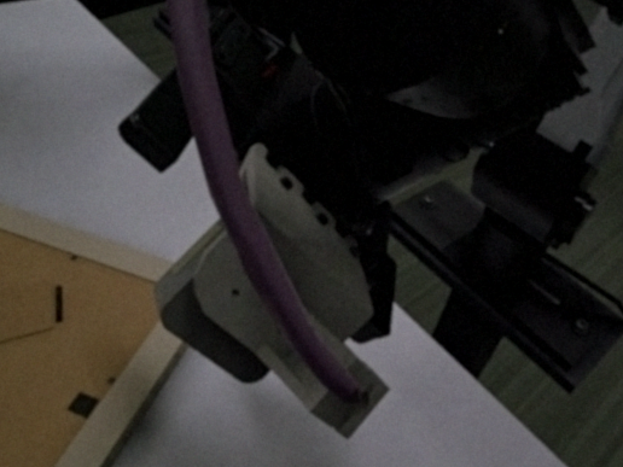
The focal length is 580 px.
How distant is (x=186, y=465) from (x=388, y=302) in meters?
0.186

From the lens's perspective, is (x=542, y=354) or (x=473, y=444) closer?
(x=473, y=444)

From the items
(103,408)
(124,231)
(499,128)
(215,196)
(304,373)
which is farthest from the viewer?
(124,231)

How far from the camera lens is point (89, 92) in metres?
0.624

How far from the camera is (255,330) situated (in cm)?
18.2

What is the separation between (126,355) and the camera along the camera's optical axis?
40.5 centimetres

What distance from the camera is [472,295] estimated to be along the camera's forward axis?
0.475 meters

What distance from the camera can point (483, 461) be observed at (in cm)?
38.6

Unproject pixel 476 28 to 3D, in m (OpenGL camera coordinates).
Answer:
(0.036, 0.045, -0.121)

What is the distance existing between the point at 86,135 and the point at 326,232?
1.395 ft

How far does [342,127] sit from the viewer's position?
0.222 metres

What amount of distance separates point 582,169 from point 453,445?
8.25 inches

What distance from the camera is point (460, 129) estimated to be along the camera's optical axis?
0.678ft

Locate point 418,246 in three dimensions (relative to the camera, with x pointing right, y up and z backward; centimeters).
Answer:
(9.7, -1.2, -50.8)

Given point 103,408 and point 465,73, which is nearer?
point 465,73

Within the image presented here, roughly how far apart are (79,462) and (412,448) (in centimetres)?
20.0

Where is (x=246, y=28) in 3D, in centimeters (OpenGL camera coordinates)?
(-2.8, 9.6, -27.6)

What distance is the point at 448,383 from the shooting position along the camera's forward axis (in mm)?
426

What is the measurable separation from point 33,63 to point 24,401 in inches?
15.72

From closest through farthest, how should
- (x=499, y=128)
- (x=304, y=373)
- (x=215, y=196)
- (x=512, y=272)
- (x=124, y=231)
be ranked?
(x=215, y=196), (x=304, y=373), (x=499, y=128), (x=512, y=272), (x=124, y=231)

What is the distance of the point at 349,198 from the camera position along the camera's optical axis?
0.238m

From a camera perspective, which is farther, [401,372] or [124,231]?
[124,231]

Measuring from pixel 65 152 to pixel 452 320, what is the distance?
384mm
